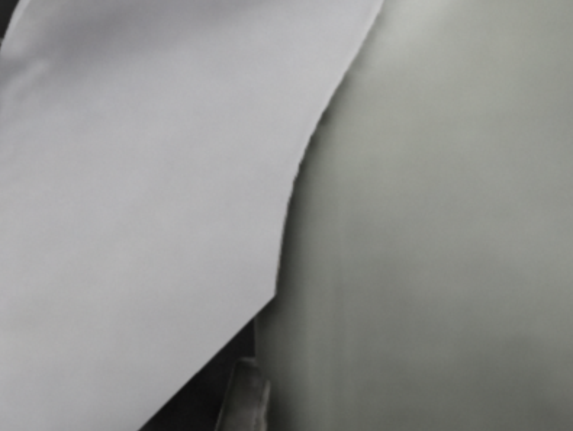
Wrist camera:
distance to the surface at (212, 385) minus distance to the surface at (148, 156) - 3.0 in
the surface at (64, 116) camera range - 5.4 in
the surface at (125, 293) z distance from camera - 5.3 in
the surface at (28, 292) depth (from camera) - 5.3 in
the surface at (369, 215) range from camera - 5.4 in
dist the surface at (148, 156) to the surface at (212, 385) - 3.7 in
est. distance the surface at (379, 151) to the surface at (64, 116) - 2.2 in
